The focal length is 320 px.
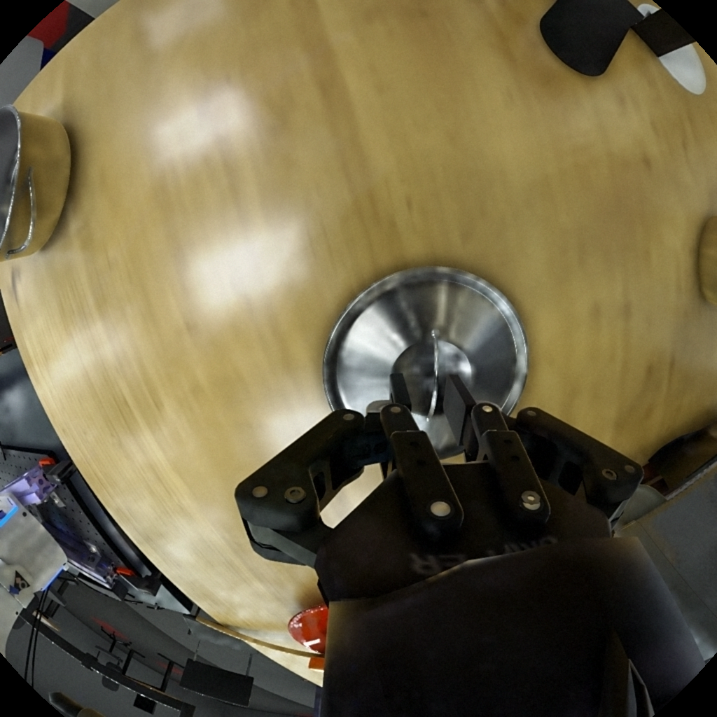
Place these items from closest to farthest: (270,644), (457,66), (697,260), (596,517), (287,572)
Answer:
(596,517), (457,66), (697,260), (287,572), (270,644)

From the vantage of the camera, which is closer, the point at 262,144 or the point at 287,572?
the point at 262,144

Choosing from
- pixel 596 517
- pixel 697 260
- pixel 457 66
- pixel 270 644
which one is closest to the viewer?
pixel 596 517

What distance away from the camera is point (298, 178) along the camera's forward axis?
0.473 feet

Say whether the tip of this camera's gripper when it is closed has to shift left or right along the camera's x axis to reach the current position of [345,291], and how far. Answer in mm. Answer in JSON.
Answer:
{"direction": "left", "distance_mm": 42}

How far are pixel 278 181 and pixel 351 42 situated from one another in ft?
0.31

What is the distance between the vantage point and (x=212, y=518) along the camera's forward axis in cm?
23.6

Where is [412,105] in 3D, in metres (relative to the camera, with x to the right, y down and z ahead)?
(0.028, -0.131, 0.127)

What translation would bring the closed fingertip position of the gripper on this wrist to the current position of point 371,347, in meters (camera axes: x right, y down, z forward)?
(-0.028, -0.022, 0.000)

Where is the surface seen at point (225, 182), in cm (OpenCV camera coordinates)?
(-7.2, -9.5, 14.4)

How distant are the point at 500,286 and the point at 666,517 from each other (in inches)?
7.89

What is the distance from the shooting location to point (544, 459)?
0.11m

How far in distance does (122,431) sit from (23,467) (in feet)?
1.43

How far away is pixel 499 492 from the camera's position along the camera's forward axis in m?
0.08

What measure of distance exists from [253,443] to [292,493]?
135 millimetres

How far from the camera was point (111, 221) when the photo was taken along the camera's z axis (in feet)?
0.49

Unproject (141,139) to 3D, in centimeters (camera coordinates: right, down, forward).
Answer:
(-13.4, -13.5, 13.2)

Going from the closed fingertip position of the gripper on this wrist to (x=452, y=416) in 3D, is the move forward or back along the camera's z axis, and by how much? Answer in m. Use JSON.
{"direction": "back", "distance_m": 0.018}

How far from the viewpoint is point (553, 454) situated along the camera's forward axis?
0.11 metres

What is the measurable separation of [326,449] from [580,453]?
3.54 inches

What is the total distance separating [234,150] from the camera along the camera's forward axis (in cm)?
13.8

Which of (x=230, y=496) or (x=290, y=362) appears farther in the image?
(x=230, y=496)

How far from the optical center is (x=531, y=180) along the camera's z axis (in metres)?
0.14

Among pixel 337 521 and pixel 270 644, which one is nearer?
pixel 337 521

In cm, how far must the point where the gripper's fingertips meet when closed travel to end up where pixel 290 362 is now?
7.6

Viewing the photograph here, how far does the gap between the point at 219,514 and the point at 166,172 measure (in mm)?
259

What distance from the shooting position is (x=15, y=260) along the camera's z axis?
0.511ft
